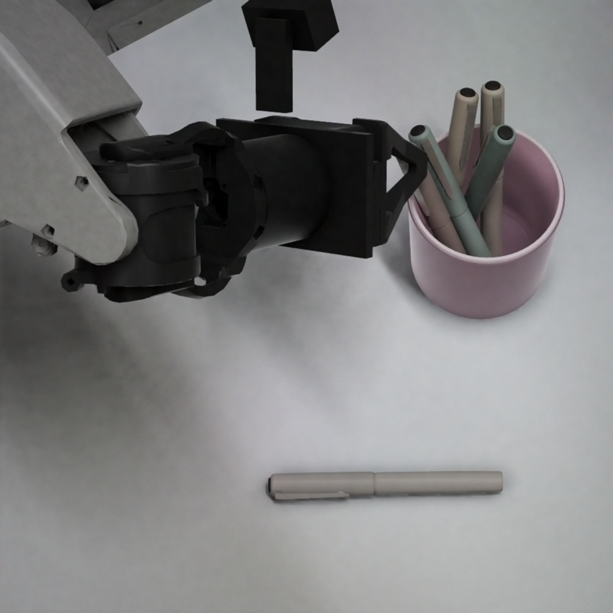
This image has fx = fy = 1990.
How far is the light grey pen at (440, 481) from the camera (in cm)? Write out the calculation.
Real size ≈ 7.6 cm
Edges: (373, 483), (502, 481)
Size in pixels = √((502 - 373)² + (483 - 481)²) = 129 px
Depth = focal length × real size / size in pixels = 1990 × 7.6 / 129 = 117.2 cm
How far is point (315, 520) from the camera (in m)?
1.184
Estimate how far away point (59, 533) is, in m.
1.187
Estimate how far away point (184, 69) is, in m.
1.309
